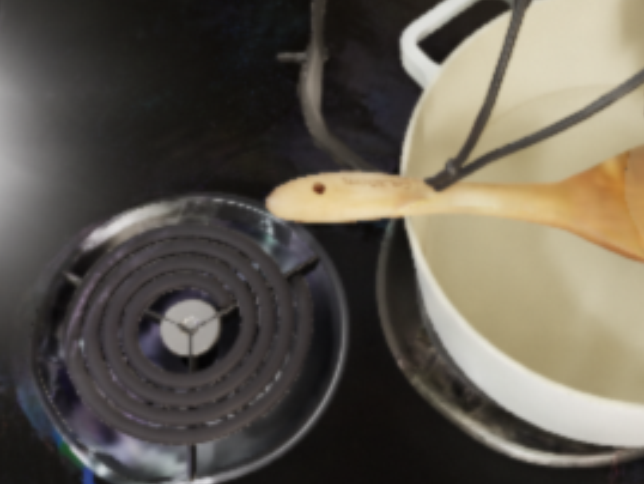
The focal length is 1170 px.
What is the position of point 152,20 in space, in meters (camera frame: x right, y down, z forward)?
(-0.112, -0.147, 0.794)

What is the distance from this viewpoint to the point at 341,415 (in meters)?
0.663

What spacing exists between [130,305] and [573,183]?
26.5 cm

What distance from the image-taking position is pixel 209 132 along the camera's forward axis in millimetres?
753

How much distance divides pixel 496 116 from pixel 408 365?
15.8cm

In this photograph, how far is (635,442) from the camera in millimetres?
597

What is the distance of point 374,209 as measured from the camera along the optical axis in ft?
1.854

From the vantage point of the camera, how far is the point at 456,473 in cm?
64.3

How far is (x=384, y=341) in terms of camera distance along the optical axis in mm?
680

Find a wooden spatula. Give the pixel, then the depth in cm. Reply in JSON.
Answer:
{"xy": [343, 200], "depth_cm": 55.7}

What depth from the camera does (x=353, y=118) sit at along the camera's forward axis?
748mm

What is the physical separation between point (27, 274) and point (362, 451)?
0.756 feet

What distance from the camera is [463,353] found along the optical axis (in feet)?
1.963

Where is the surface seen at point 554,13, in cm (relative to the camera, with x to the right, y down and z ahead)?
(13.0, -12.8, 64.4)

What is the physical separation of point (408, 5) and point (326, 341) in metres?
0.239
